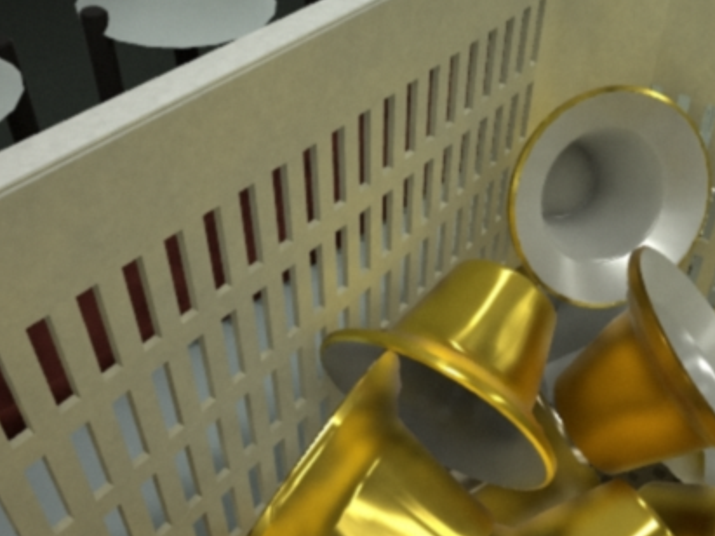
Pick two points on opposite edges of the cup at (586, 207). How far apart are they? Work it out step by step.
Real span ≈ 10.4 cm
Endpoints: (516, 255), (699, 133)
Span in pixels = √((699 − 516)² + (255 − 133)²) = 220 px
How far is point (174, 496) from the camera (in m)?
0.282
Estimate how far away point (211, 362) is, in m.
0.267
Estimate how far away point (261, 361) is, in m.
0.293
